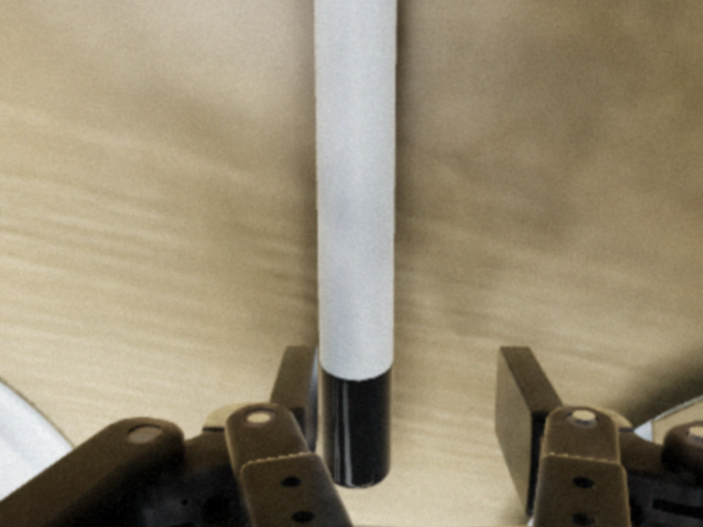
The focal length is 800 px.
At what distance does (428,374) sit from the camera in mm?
212

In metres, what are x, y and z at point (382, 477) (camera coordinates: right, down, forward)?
(0.008, 0.056, 0.207)

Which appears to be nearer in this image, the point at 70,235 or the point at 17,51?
the point at 17,51

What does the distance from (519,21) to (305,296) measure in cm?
8.2

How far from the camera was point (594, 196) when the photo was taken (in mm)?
189

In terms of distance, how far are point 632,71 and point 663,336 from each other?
7.2cm

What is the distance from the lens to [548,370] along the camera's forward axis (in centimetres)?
21.2

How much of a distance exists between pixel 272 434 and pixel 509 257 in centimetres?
8.9

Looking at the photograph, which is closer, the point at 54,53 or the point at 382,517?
the point at 54,53

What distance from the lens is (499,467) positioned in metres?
0.23

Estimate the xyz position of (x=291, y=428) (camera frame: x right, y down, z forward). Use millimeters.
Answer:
(-10, 27, 132)

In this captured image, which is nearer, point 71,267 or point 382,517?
point 71,267

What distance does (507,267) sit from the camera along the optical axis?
19.8 centimetres

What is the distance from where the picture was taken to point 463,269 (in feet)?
0.65

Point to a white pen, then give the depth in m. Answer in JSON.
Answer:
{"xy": [350, 157], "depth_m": 0.166}

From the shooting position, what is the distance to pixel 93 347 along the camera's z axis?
0.680ft

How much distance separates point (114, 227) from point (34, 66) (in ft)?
0.13

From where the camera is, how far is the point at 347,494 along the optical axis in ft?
0.76
